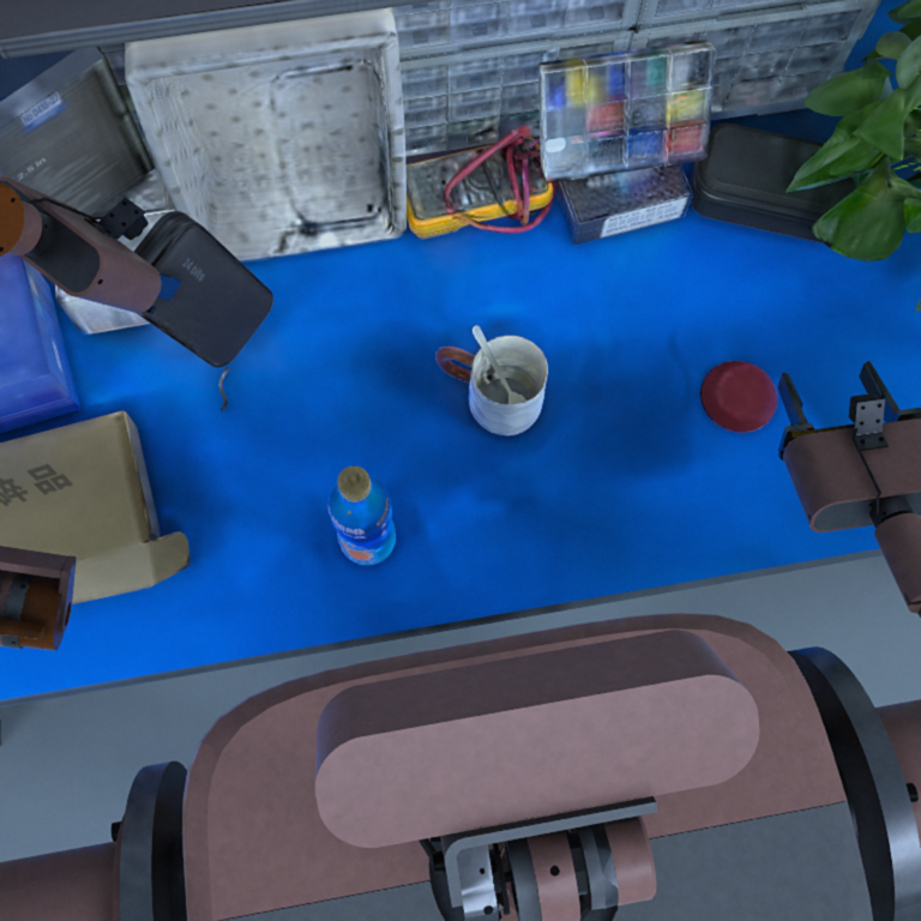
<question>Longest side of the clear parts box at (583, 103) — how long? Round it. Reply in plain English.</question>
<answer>Looks like 0.2 m.</answer>
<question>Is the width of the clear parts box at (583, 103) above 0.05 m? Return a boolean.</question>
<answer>true</answer>
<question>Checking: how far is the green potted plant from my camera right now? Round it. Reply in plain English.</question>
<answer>1.2 m from the camera.</answer>
